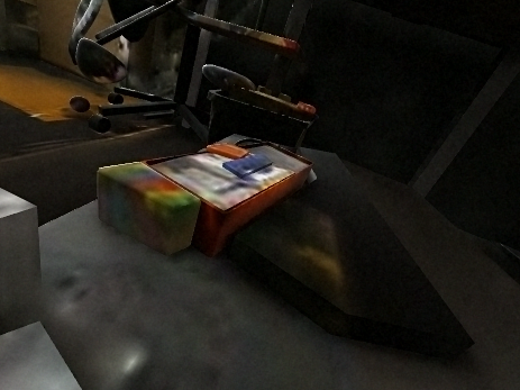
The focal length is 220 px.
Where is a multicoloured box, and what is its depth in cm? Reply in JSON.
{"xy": [146, 216], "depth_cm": 19.3}
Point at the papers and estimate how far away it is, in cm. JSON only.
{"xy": [201, 174], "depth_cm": 25.0}
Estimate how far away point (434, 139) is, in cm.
89.0
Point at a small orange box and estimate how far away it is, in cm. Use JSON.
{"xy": [229, 151], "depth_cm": 32.5}
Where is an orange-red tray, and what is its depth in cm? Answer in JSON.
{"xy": [213, 218], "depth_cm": 20.3}
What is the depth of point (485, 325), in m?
0.275
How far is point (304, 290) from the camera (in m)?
0.195
